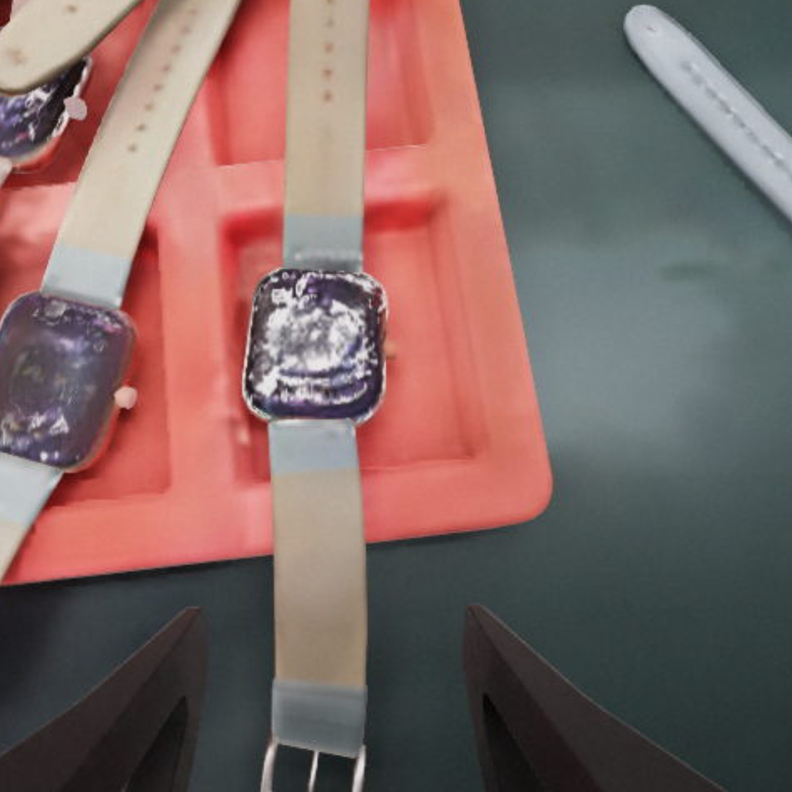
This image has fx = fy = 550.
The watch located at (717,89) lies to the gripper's right.
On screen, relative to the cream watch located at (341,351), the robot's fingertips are lower.
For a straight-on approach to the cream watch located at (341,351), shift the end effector 0.002 meters to the right and 0.043 meters up.
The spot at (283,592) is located 0.020 meters from the end effector's fingertips.
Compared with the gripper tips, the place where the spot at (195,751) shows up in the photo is lower.
